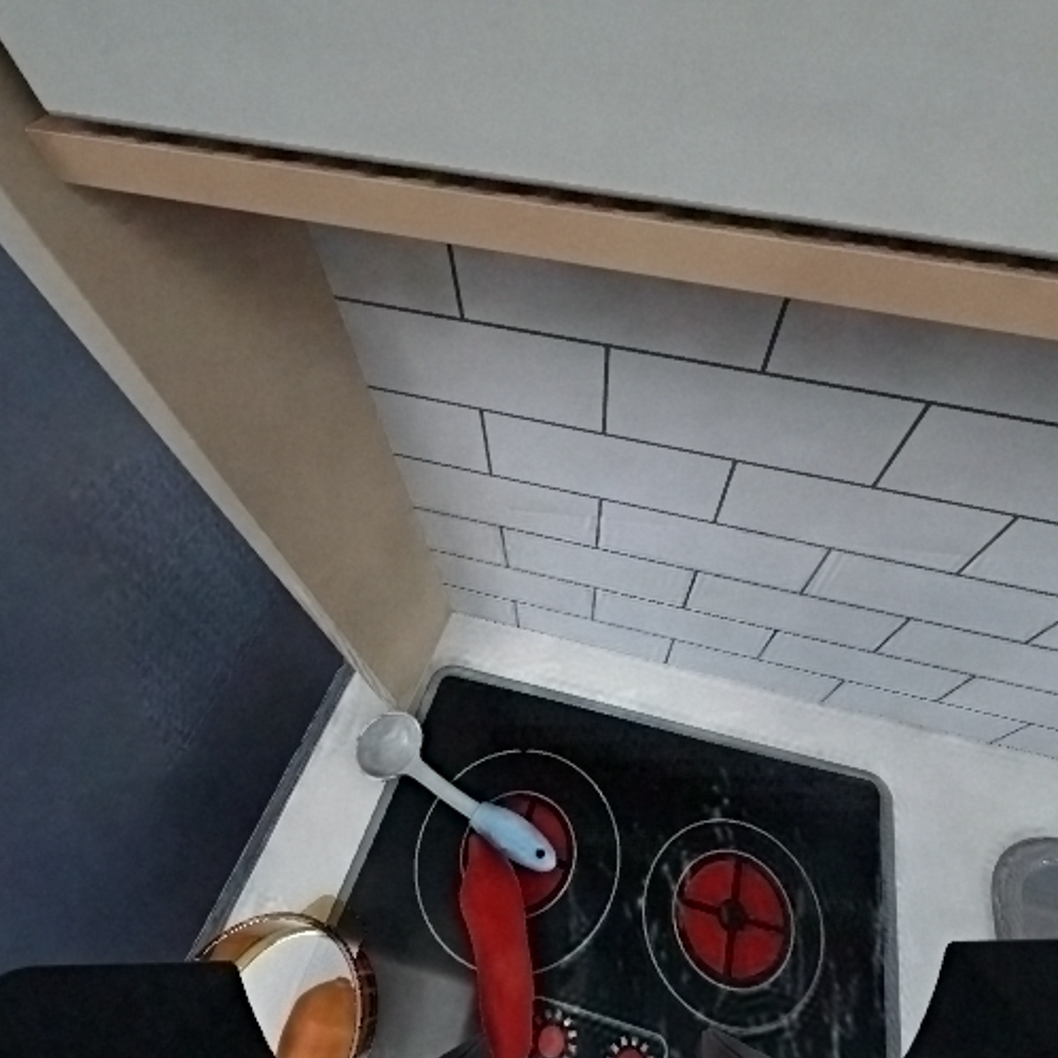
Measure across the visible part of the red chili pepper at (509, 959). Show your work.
Physical size ≈ 2.5 cm
Opposite edges: (477, 964), (529, 956)
Size in the image = √((529 - 477)² + (964 - 956)²) = 53 px
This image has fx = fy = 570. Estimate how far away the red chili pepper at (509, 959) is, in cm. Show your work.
Depth = focal length × physical size / size in the image = 570 × 2.5 / 53 = 26.9 cm
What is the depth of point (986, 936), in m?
0.288
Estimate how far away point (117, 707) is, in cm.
37.1
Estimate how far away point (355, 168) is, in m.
0.097
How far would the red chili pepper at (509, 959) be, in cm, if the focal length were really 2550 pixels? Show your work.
Depth = focal length × physical size / size in the image = 2550 × 2.5 / 53 = 120.3 cm
